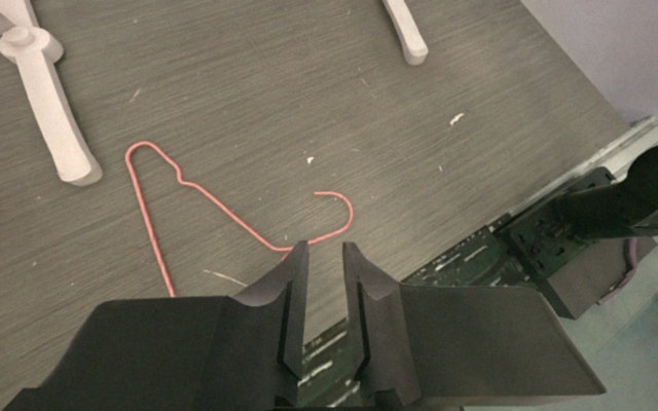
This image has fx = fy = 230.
For alignment with the spot at pixel (423, 277), is a left correction of the hand required?
Nope
Project the fingertip-to-spot at pixel (11, 141) vector onto the approach axis: how long is it, in centimetres? Just the number.
16.0
I want to know how far the spot at pixel (49, 257) is from the camera. Use centimetres. Just the number.
24.2
